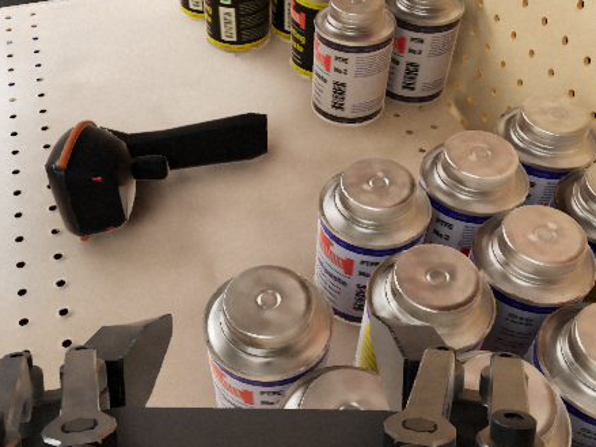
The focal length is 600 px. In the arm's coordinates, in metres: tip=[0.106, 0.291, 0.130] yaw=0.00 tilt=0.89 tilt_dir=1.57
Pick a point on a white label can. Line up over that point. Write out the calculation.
White label can: pixel (345, 44)
Going straight down, the gripper lands at: (274, 423)
Error right in the image: about 0.050 m
Error up in the image: about 0.315 m
Image right, in the arm's axes = (cos(yaw), sin(yaw)) = (cos(0.00), sin(0.00)) = (1.000, 0.000)
Image up, in the arm's axes = (-sin(yaw), cos(yaw)) = (0.000, 1.000)
Move = error right * image right + error up * image up = 0.050 * (1.000, 0.000) + 0.315 * (0.000, 1.000) = (0.050, 0.315) m
Goal = tip + move = (0.106, 0.291) + (0.050, 0.315) = (0.156, 0.606) m
Length of the move = sqrt(0.050^2 + 0.315^2) = 0.319 m
Already lined up (within 0.02 m)? 0.319 >= 0.02, so no
